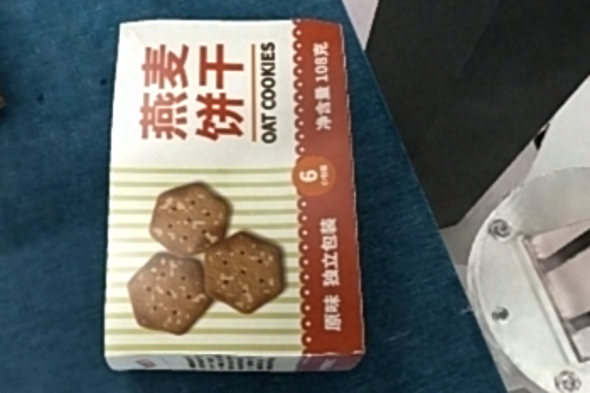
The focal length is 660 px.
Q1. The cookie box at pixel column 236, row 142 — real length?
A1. around 15.2 centimeters

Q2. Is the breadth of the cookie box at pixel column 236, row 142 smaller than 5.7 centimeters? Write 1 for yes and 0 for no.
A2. 0

